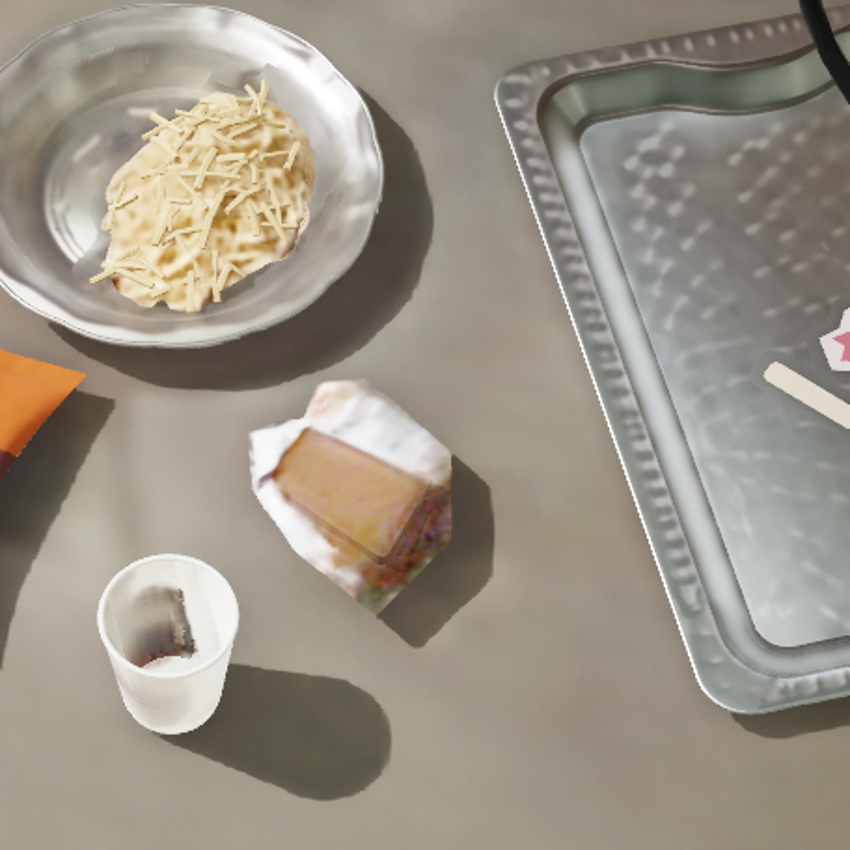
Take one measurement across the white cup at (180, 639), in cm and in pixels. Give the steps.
Real size ~ 4.9 cm
Endpoints: (112, 663), (238, 619)
Apparent size = sqrt((238 - 112)**2 + (663 - 619)**2) = 133 px
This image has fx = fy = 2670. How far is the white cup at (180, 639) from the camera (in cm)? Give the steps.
Depth = focal length * real size / apparent size = 2670 * 4.9 / 133 = 98.4 cm
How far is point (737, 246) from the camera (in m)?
1.15
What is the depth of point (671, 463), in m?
1.08
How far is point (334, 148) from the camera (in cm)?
115.2
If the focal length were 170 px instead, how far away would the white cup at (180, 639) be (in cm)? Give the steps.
Depth = focal length * real size / apparent size = 170 * 4.9 / 133 = 6.3 cm
